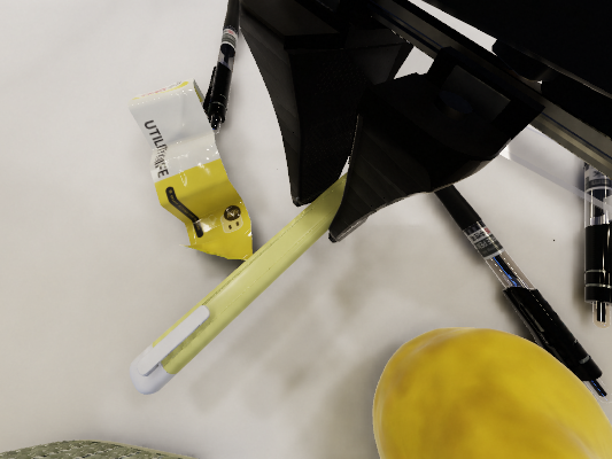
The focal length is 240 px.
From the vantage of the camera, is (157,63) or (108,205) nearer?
(108,205)

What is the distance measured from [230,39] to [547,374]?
26.1cm

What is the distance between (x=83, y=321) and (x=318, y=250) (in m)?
0.135

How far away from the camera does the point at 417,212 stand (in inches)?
5.57

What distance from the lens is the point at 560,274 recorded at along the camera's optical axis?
12.1 cm

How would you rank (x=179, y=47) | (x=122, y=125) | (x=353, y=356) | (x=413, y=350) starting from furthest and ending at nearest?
1. (x=179, y=47)
2. (x=122, y=125)
3. (x=353, y=356)
4. (x=413, y=350)

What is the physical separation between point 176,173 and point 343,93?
0.346 ft

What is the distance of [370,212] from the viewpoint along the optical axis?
71mm

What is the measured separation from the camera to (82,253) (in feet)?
0.520

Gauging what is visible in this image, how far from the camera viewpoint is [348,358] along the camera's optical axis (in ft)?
0.400

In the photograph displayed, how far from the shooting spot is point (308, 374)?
0.122 metres

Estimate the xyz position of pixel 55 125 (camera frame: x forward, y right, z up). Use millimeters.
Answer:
(194, -179, 76)

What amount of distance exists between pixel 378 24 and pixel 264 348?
5.51 inches

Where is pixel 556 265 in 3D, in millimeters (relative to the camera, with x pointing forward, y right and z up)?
(123, 141, -20)

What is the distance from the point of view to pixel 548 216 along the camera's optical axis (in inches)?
5.17

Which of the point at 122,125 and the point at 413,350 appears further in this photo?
the point at 122,125

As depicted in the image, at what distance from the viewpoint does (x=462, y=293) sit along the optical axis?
124 millimetres
